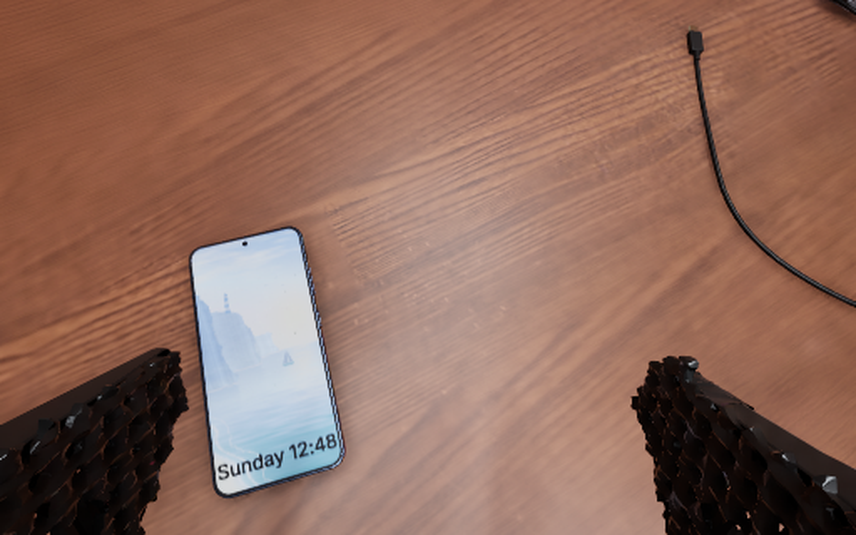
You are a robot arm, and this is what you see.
Is the gripper going to be short of the phone located at (264, 343) even after moving 0.29 m in the direction it points? True or false? False.
What distance is the spot at (157, 228) from the robot's fingertips? Answer in meters. Number only. 0.293
Would you say the phone located at (264, 343) is left or right of the gripper? left
Which way, and how far, should the hand shift sideways to be centered on the spot at (264, 413)? Answer in meters. left 0.093
